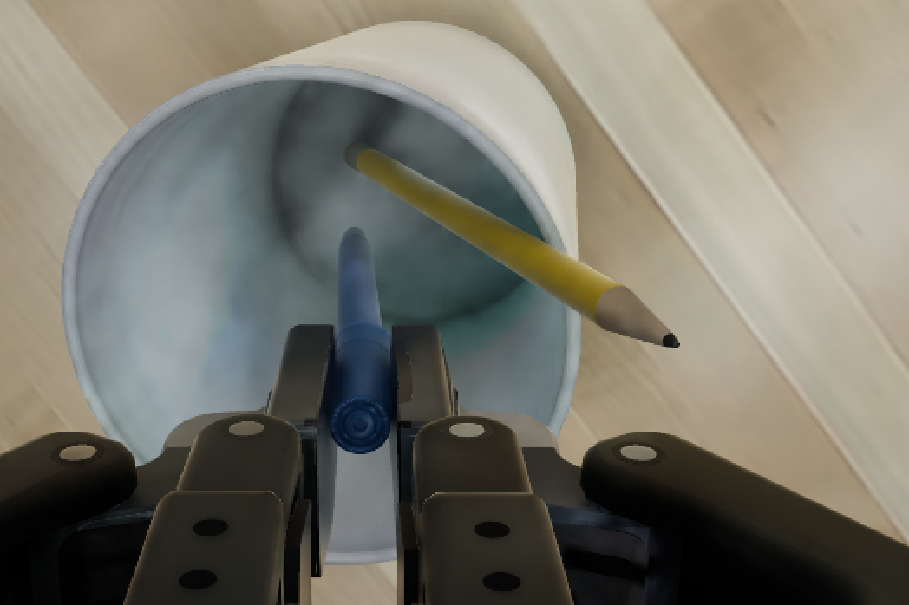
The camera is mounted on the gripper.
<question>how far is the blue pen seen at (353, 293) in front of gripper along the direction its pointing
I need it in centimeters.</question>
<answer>Looks like 4.2 cm.</answer>
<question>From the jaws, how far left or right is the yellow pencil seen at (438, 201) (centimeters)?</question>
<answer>It's 1.4 cm right.</answer>
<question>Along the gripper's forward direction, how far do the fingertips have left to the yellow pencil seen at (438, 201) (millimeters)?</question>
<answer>Roughly 83 mm ahead of the tips.</answer>
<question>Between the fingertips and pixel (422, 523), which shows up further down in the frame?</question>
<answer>Pixel (422, 523) is further down in the frame.</answer>
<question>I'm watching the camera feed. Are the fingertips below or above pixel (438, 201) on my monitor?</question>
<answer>In the camera image, the fingertips are below pixel (438, 201).</answer>
